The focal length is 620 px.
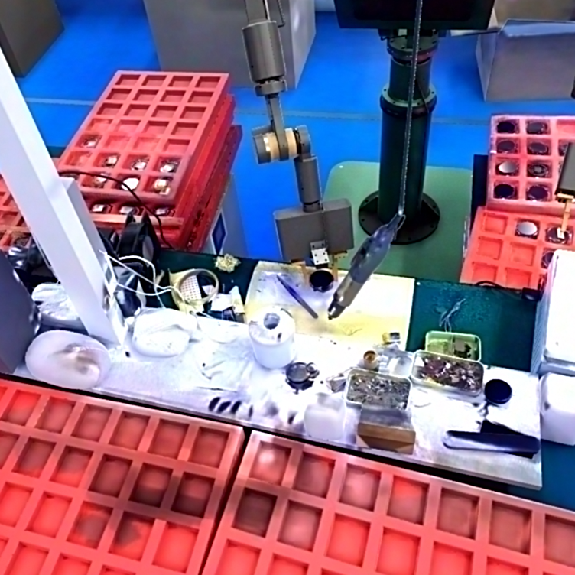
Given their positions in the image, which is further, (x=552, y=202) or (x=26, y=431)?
(x=552, y=202)

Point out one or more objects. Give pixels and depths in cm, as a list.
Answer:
- red tray (231, 139): 171.0 cm
- white container (573, 401): 97.0 cm
- grey electric screwdriver (350, 284): 109.9 cm

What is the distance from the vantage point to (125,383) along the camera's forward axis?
1072mm

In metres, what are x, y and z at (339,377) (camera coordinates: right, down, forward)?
(0.086, 0.150, 1.048)

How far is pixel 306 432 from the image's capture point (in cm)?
99.2

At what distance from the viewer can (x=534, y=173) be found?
1.55 meters

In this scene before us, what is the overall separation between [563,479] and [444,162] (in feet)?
5.64

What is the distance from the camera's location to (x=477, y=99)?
2754 mm

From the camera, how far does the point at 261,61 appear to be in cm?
102.8

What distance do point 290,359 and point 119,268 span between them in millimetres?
414

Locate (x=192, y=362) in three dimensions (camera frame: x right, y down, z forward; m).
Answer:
(-0.168, 0.132, 1.090)

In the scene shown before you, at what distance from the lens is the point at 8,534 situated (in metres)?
0.92

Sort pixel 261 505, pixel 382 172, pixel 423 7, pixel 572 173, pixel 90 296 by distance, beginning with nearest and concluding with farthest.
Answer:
pixel 261 505, pixel 90 296, pixel 572 173, pixel 423 7, pixel 382 172

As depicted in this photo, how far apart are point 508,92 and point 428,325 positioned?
1860 mm

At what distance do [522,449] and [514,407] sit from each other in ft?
0.25

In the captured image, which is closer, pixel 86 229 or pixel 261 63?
pixel 86 229

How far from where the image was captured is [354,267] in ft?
3.55

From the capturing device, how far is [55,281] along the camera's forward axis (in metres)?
1.20
